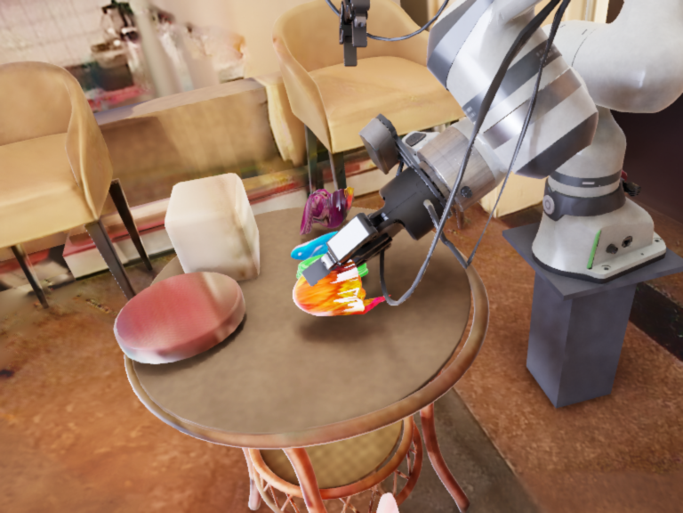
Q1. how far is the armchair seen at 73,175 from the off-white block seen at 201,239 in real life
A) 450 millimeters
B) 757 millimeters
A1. B

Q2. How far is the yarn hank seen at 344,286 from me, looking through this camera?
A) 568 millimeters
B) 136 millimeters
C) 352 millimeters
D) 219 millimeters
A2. A

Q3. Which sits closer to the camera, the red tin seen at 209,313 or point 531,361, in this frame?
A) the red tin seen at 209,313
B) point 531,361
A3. A

